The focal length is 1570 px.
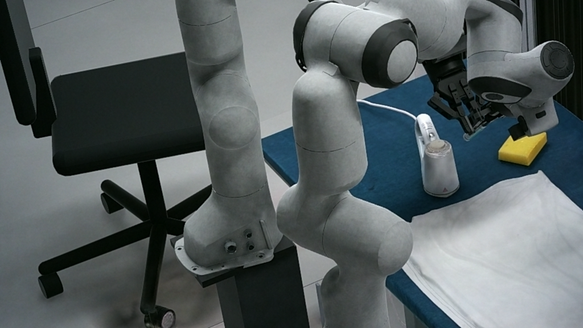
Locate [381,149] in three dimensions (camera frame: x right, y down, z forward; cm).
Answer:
(19.4, -3.1, 339.9)

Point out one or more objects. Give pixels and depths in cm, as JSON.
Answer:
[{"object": "white handheld steamer", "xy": [434, 177], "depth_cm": 320.9}]

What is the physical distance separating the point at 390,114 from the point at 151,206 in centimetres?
99.9

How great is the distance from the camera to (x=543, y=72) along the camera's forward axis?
2706mm

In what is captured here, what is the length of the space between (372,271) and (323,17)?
1.381 feet

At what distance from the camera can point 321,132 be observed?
243.9 cm

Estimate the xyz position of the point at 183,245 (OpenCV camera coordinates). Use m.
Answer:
(-0.218, 0.165, 3.177)

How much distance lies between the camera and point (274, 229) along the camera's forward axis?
3137 millimetres

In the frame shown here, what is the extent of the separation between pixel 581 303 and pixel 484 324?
0.184m

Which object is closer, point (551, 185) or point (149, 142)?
point (551, 185)

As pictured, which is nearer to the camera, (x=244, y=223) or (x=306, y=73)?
(x=306, y=73)

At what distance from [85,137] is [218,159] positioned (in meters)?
1.043

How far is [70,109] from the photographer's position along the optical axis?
410.2 centimetres

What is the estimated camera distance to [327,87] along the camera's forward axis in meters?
2.421

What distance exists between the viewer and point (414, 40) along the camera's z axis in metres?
2.419

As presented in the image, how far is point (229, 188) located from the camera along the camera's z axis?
3054 mm

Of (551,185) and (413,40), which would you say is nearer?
(413,40)

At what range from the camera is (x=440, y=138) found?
3405 millimetres
